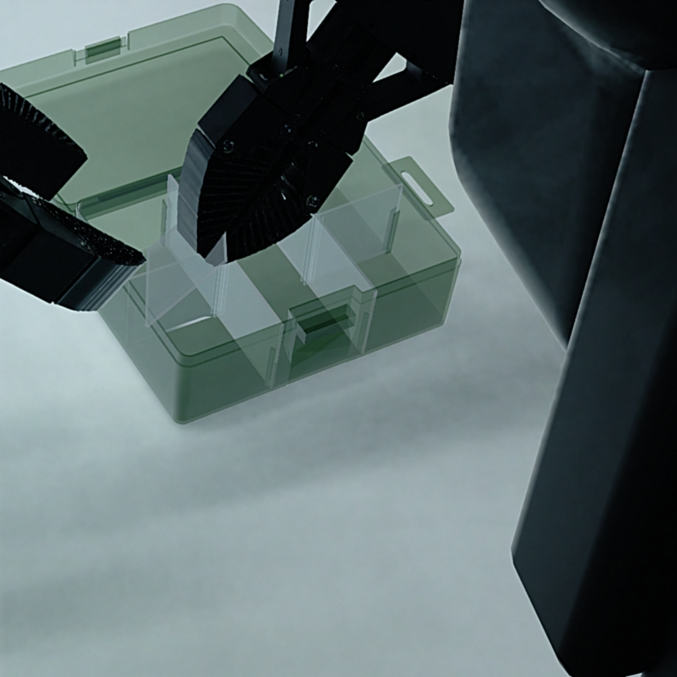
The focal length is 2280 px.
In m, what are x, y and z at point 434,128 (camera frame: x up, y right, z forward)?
(0.115, 0.052, 1.246)

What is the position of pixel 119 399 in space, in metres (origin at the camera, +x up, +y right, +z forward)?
(-0.029, -0.105, 1.093)

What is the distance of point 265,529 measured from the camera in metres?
1.051

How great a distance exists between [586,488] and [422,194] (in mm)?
674

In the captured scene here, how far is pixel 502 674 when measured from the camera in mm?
1012

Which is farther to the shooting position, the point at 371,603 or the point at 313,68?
the point at 371,603

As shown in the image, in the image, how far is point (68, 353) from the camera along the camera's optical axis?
1.109 metres

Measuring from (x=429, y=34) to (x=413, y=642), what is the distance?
0.273 metres

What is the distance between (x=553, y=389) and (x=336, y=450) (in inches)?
4.64

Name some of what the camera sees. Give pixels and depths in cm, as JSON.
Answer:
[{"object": "short clear divider", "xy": [168, 268], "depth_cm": 98.0}]

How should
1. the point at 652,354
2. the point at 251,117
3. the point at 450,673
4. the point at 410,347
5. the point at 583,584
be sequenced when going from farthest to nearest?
1. the point at 410,347
2. the point at 450,673
3. the point at 251,117
4. the point at 583,584
5. the point at 652,354

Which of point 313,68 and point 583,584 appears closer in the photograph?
point 583,584

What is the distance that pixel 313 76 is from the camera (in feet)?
3.093

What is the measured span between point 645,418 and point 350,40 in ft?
1.492

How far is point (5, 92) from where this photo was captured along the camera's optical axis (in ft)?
3.114

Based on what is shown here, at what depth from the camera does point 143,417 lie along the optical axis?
1.087 meters

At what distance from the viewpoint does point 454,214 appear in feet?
3.948

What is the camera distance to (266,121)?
94.2cm
